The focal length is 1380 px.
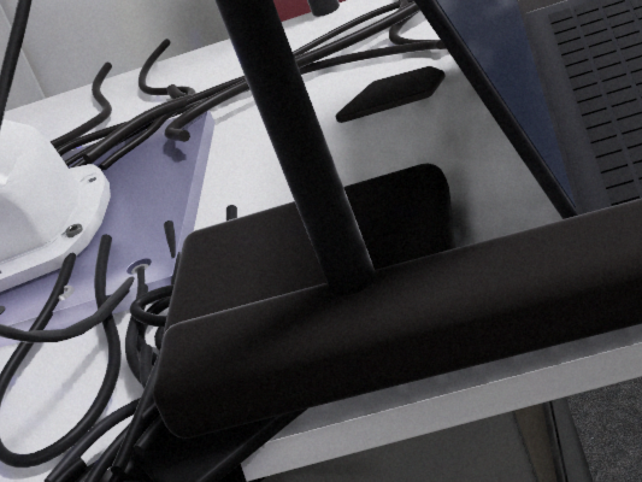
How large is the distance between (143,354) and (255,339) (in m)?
0.11

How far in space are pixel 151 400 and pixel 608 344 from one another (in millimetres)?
248

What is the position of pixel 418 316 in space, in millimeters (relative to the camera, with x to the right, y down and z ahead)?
(49, 37, 685)

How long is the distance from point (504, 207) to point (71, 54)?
1964mm

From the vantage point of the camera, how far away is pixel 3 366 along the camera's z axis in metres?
0.88

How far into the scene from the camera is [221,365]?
704mm

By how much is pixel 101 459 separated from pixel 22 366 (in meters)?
0.18

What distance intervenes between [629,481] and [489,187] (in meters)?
0.94

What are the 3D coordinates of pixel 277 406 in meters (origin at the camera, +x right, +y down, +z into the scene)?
(-0.022, 0.085, 0.706)

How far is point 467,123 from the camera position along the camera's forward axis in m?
0.95

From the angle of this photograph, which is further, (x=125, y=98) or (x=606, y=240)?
(x=125, y=98)

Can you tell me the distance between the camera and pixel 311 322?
0.71 meters

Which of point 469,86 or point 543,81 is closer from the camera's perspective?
point 543,81

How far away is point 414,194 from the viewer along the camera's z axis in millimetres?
819

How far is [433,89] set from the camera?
1.00 meters

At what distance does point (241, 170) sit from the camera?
3.304 ft

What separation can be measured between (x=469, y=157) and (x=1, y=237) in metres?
0.32

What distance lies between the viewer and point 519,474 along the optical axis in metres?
0.80

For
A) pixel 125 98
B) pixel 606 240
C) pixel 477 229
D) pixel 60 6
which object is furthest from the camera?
pixel 60 6

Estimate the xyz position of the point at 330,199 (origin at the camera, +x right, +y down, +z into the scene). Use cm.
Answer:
(0.5, -2.1, 69.4)

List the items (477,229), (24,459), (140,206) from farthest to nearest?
(140,206) > (477,229) > (24,459)

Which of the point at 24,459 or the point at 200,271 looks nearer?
the point at 24,459

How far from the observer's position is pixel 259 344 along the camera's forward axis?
708mm
